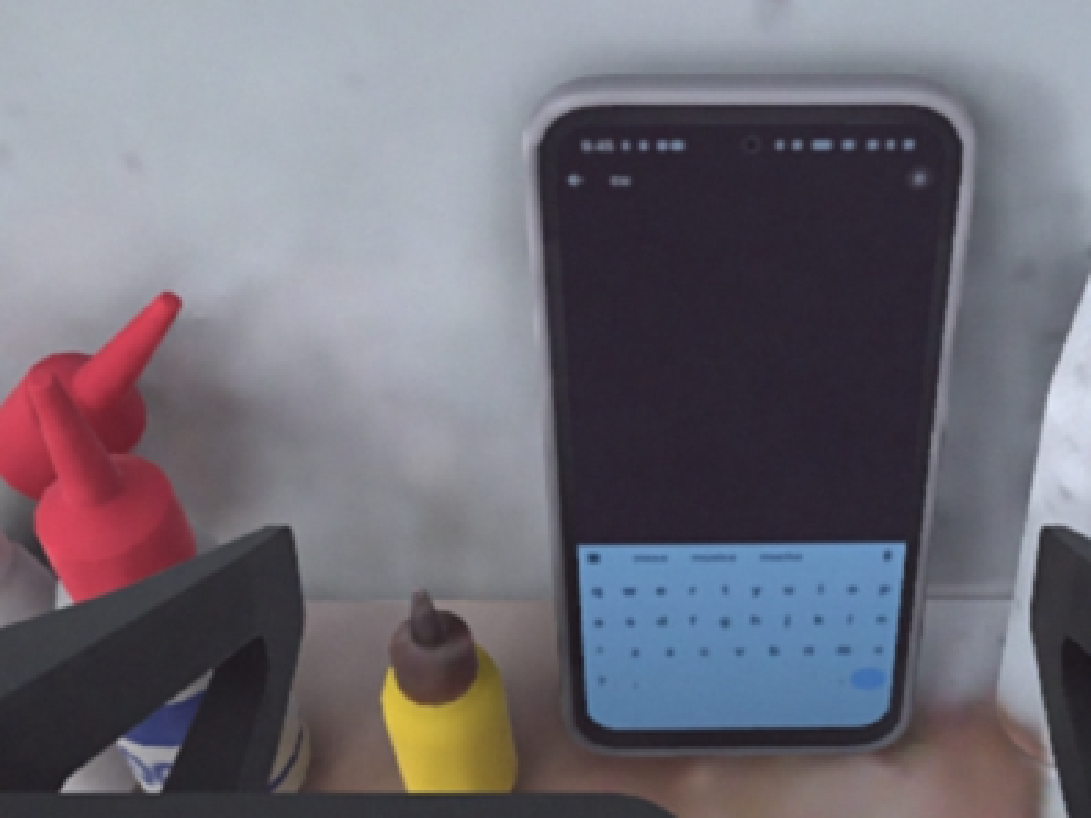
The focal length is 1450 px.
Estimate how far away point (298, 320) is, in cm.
31.1
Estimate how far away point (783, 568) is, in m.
0.32
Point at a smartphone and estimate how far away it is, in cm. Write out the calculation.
Pixel: (739, 249)
Endpoints: (539, 415), (947, 415)
Size in the image = 947 − 539 = 408 px
True size ≈ 8.3 cm
Distance from the camera = focal length × true size / size in the image = 1450 × 8.3 / 408 = 29.5 cm
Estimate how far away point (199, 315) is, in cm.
30.9
